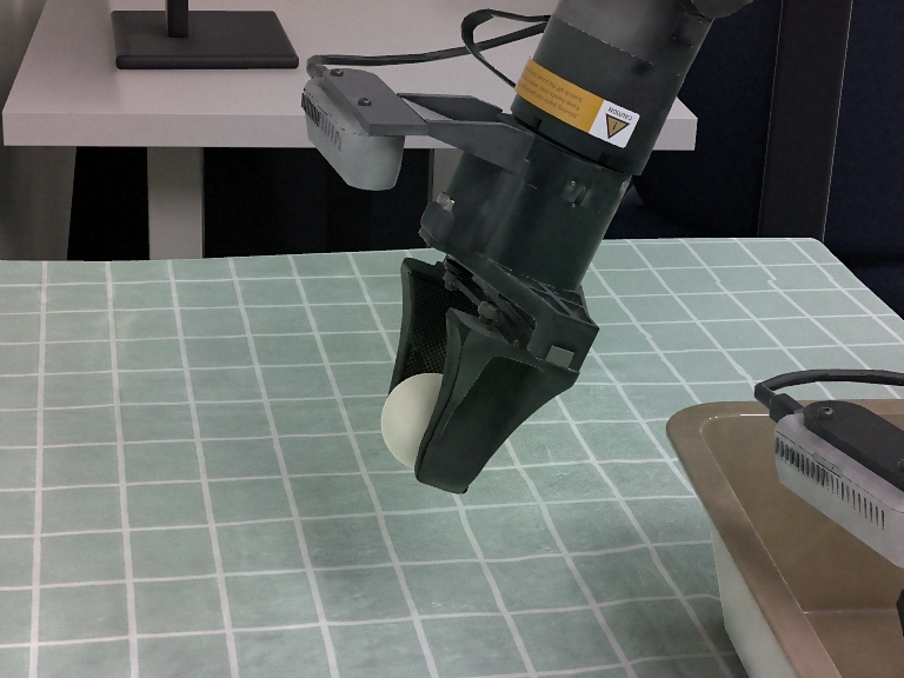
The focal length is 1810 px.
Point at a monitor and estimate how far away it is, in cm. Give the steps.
Position in the image: (132, 45)
Edge pixels: (112, 34), (286, 34)
Apparent span = 286 - 112 = 174 px
Real span ≈ 16.9 cm
Distance = focal length × real span / apparent span = 1810 × 16.9 / 174 = 175.8 cm
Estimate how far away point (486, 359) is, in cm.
68.1
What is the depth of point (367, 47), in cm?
179.8
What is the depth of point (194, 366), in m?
1.021
